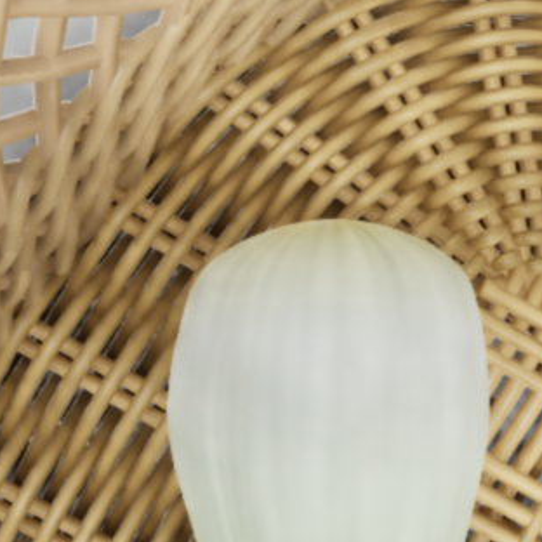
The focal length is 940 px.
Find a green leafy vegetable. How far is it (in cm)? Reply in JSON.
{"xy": [310, 436], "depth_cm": 12.1}
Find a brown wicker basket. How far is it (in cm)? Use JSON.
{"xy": [383, 108], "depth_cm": 17.4}
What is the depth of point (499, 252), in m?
0.180
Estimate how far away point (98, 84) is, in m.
0.152
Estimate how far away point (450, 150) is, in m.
0.169
